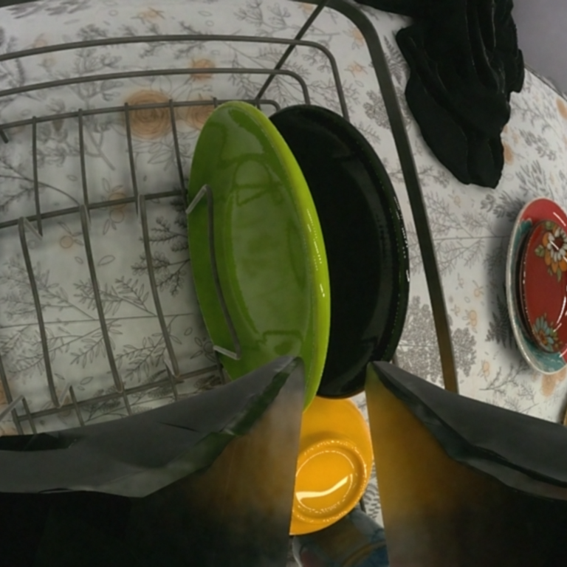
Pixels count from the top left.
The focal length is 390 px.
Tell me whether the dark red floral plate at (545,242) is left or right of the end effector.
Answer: right
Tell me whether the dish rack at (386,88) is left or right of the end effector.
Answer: right
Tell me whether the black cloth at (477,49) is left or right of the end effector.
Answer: right
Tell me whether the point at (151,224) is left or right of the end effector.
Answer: left
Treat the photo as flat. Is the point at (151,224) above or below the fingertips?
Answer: above
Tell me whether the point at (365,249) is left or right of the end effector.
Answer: right
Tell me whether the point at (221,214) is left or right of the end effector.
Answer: left
